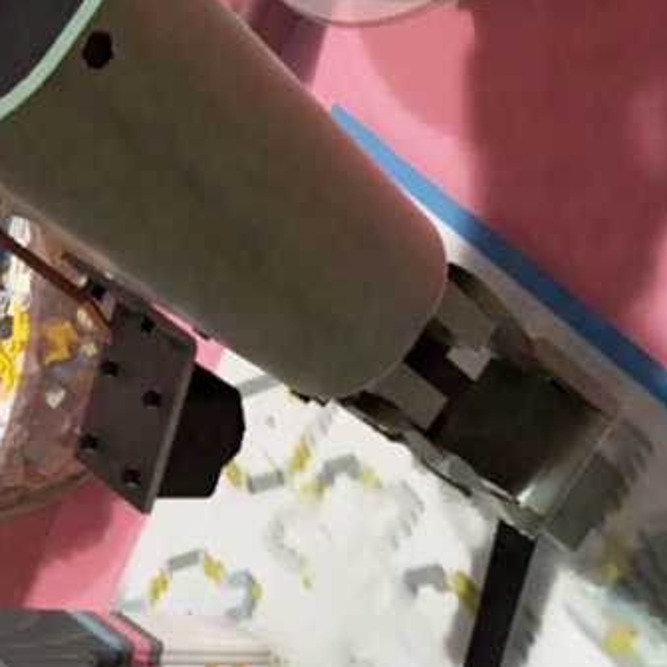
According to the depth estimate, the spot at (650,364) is 37 centimetres from the camera.
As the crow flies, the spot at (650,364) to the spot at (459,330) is 11 centimetres.
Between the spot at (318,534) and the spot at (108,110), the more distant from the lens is the spot at (318,534).
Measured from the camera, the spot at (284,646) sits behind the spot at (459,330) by 19 centimetres.
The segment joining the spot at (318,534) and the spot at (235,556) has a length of 4 centimetres.
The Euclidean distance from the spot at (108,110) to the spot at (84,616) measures 27 centimetres.
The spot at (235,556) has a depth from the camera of 49 centimetres.
